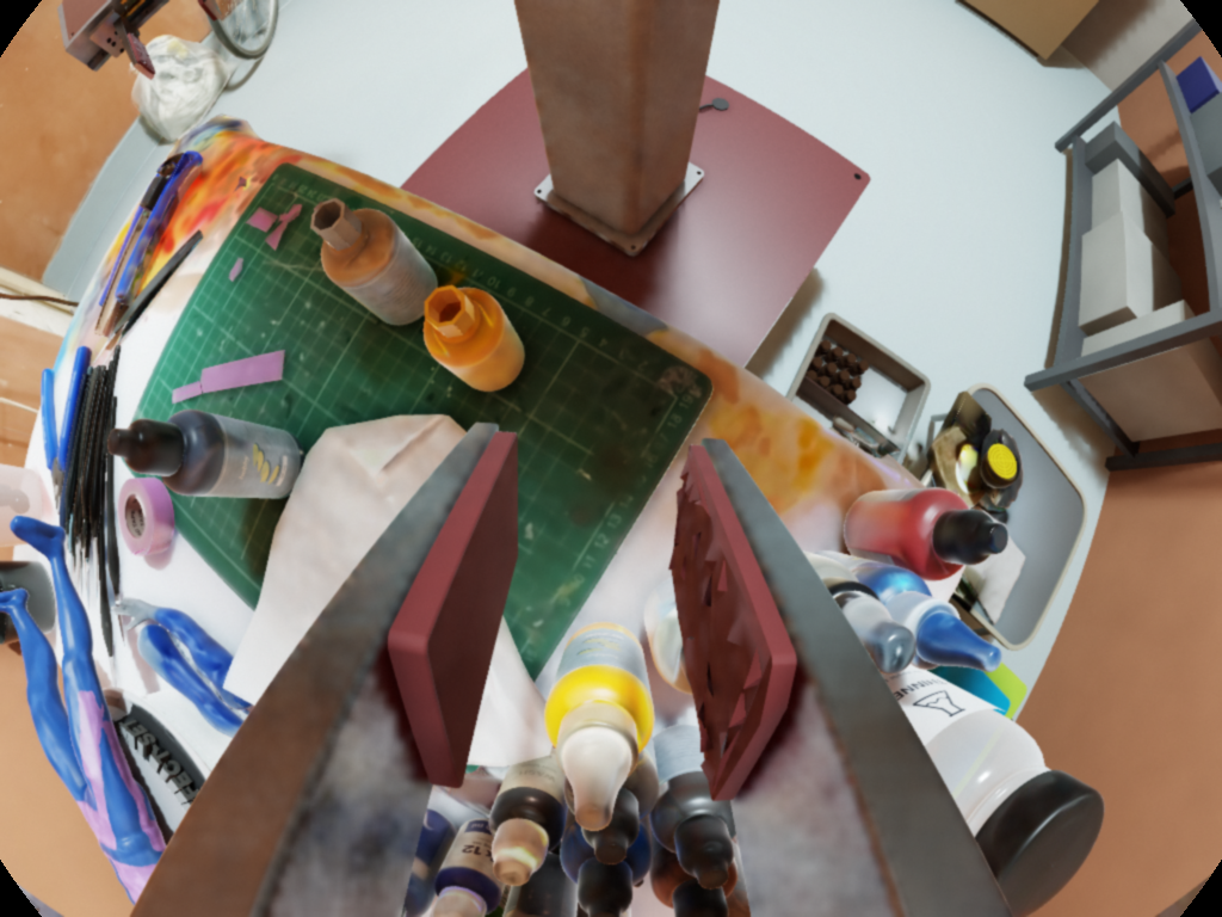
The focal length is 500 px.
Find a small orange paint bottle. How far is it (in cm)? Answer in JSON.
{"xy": [487, 355], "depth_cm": 17.1}
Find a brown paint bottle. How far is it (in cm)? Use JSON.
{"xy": [389, 274], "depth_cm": 17.3}
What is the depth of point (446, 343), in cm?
16.5
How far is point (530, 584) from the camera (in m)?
0.208
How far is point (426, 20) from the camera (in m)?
1.034
